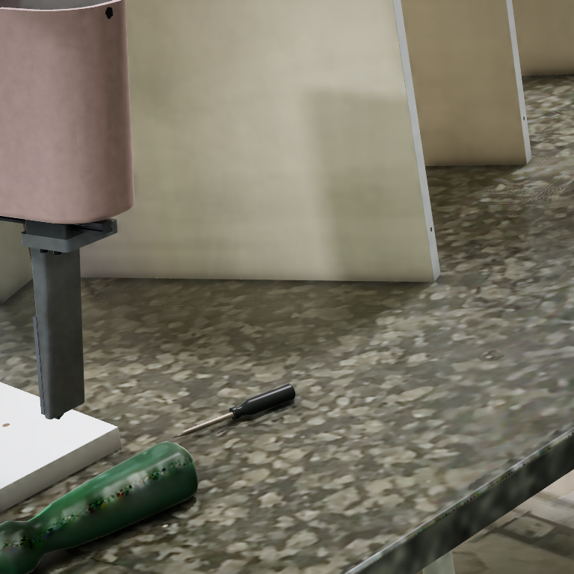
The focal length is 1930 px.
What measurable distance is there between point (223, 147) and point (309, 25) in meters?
0.10

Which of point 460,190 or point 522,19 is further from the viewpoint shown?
point 522,19

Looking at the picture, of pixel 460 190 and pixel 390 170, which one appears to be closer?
pixel 390 170

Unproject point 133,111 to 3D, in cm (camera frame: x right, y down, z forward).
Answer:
(-9.3, -10.6, 116.7)

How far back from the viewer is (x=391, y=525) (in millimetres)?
880

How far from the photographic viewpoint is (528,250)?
1.16 meters

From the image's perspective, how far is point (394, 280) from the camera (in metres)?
1.14

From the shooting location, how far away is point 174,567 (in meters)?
0.88

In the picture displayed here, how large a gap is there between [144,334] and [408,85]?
212mm

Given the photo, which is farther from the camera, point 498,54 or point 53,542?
point 498,54

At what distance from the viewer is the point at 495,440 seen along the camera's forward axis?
939mm

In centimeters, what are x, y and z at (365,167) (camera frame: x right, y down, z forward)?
(4.5, -6.9, 112.0)

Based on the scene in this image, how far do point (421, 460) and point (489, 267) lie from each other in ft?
0.77

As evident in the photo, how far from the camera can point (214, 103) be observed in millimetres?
1142

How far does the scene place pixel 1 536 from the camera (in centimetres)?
88.1

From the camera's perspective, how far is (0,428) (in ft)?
3.33

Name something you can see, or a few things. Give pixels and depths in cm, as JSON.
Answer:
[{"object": "green screwdriver", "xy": [101, 516], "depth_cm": 90.1}]

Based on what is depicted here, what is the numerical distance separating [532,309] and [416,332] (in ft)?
0.22
